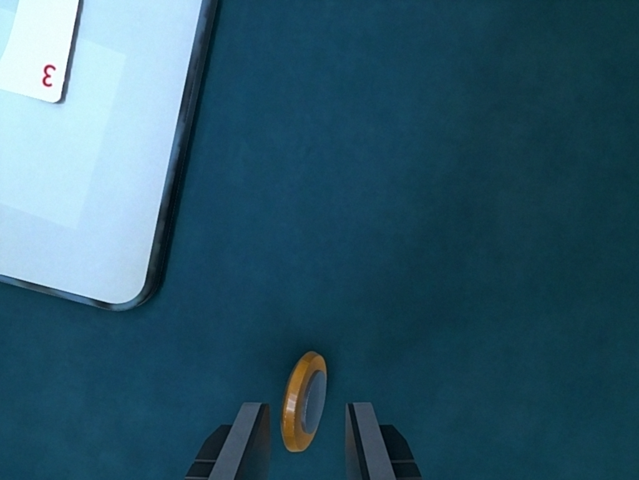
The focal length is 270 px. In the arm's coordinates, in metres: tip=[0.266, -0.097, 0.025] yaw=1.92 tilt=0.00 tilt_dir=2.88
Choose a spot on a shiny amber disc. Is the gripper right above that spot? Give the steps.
Shiny amber disc: pixel (300, 397)
Going straight down, the gripper lands at: (308, 412)
Gap right in the image: about -0.003 m
Gap up in the image: about 0.007 m
Image right, in the arm's axes = (cos(yaw), sin(yaw)) = (cos(1.92), sin(1.92)) = (-0.342, 0.940)
Image up, in the arm's axes = (-sin(yaw), cos(yaw)) = (-0.940, -0.342)
Move = gap right * image right + gap up * image up = -0.003 * (-0.342, 0.940) + 0.007 * (-0.940, -0.342) = (-0.006, -0.005) m
Goal = tip + move = (0.266, -0.097) + (-0.006, -0.005) = (0.260, -0.102) m
Length of the move = sqrt((-0.006)^2 + (-0.005)^2) = 0.008 m
Lined up (within 0.02 m)? 0.008 < 0.02, so yes
